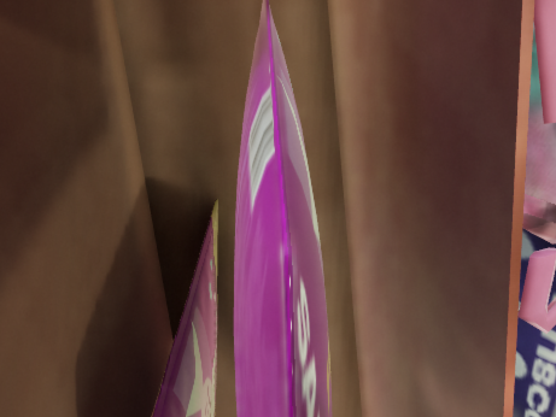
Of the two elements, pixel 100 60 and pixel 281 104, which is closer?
pixel 281 104

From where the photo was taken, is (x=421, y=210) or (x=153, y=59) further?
(x=153, y=59)

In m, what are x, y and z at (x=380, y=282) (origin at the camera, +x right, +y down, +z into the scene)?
(0.032, 0.023, 0.325)

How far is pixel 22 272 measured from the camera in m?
0.206

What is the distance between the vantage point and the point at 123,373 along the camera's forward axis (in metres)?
0.297

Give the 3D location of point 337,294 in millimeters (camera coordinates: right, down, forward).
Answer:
(22, 32, 389)

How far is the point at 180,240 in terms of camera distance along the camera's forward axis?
353 mm

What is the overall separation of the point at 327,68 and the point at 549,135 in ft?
0.274

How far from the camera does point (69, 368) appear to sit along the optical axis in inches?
9.62

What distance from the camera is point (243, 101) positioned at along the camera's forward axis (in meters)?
0.337

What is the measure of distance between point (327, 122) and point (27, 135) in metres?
0.156

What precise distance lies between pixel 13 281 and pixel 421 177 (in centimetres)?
9.8

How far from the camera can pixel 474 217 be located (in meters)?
0.205

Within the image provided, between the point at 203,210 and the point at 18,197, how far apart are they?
0.147 m

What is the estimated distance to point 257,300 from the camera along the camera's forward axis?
10.5 centimetres

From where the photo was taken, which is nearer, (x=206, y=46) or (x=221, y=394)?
(x=206, y=46)

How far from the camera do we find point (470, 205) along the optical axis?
0.206 metres
